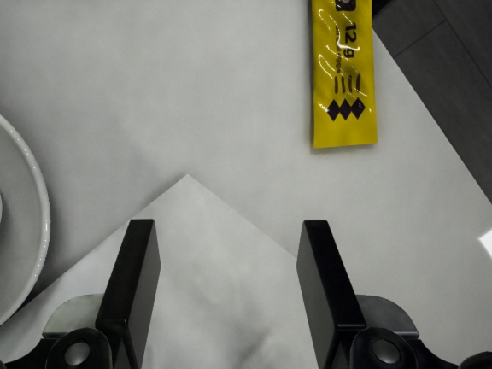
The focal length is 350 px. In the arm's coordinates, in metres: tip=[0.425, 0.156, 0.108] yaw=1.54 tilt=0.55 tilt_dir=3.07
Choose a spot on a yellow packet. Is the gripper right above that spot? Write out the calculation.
Yellow packet: at (342, 74)
Where the gripper would land: (223, 214)
Error right in the image ≈ 0.056 m
Error up in the image ≈ 0.068 m
Image right, in the arm's axes = (cos(yaw), sin(yaw)) = (cos(1.54), sin(1.54)) = (0.031, 1.000)
Image up, in the arm's axes = (-sin(yaw), cos(yaw)) = (-1.000, 0.031)
Move = error right * image right + error up * image up = 0.056 * (0.031, 1.000) + 0.068 * (-1.000, 0.031) = (-0.066, 0.058) m
New position = tip + move = (0.425, 0.156) + (-0.066, 0.058) = (0.359, 0.214) m
Distance to move = sqrt((-0.066)^2 + 0.058^2) = 0.088 m
Lined up (within 0.02 m)? 0.088 >= 0.02, so no
